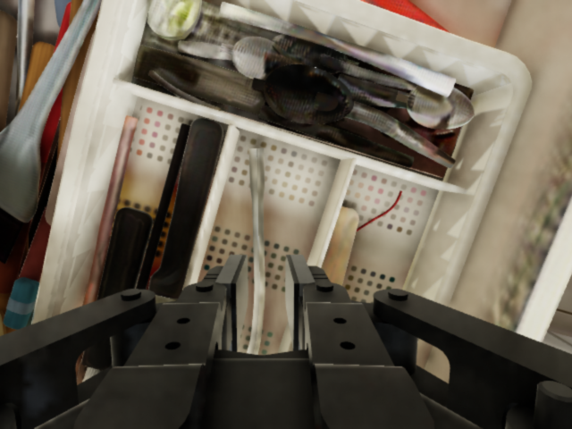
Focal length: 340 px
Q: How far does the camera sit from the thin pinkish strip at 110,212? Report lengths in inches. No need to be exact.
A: 7
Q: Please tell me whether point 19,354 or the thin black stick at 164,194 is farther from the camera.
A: thin black stick at 164,194
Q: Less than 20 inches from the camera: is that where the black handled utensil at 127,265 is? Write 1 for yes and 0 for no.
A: 1
